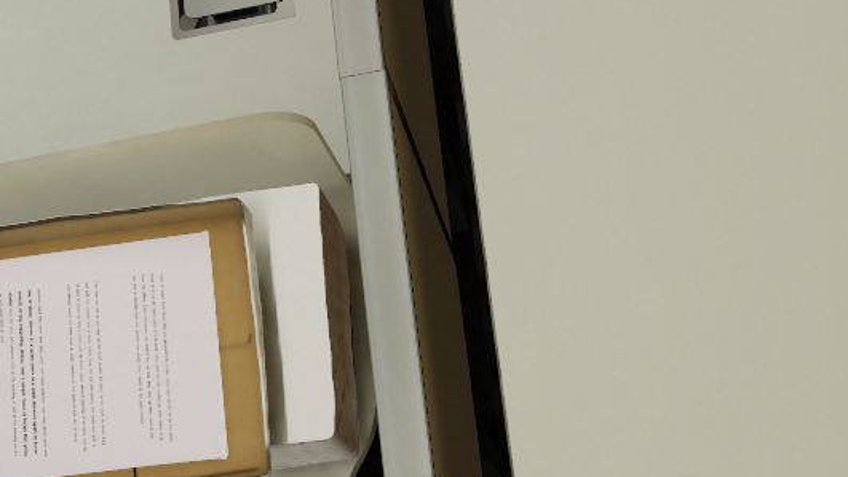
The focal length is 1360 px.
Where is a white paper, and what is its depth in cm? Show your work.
Pixel: (34, 404)
Opposite edges: (49, 253), (74, 475)
Size in the image = sqrt((74 - 49)^2 + (475 - 253)^2) = 223 px
Real size: about 21.1 cm
Depth = focal length * real size / size in the image = 1360 * 21.1 / 223 = 128.7 cm
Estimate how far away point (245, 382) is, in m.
1.217
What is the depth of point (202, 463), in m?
1.212
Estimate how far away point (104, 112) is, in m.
1.519
